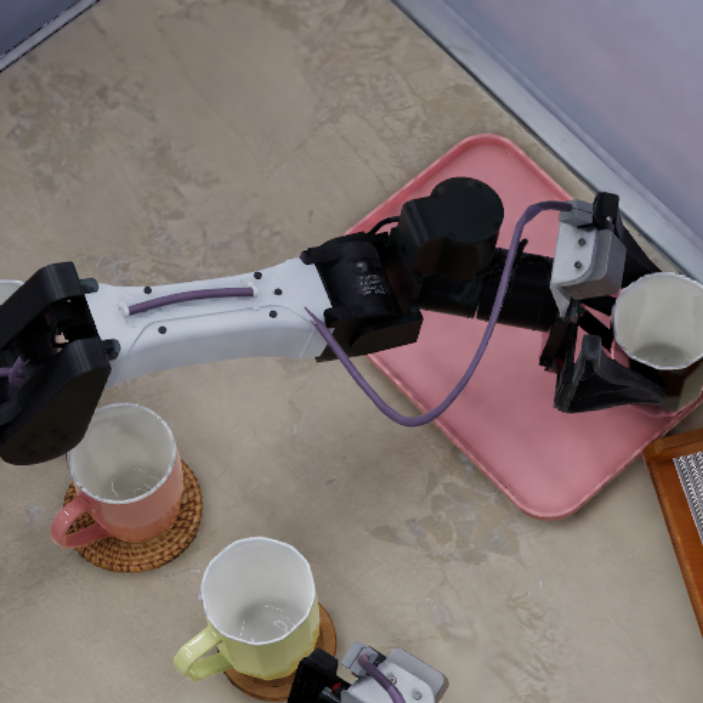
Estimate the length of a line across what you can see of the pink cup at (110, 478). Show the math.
Real span ~ 9.1 cm
Opposite edges: (68, 469), (181, 493)
Span in pixels = sqrt((181 - 68)**2 + (493 - 469)**2) = 116 px
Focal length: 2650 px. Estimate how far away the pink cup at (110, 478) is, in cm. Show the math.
Distance = focal length * real span / span in pixels = 2650 * 9.1 / 116 = 207.9 cm
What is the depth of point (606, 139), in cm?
222.4
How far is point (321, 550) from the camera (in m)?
2.066
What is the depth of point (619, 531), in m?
2.076
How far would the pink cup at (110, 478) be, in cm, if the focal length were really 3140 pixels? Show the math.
Distance = focal length * real span / span in pixels = 3140 * 9.1 / 116 = 246.3 cm
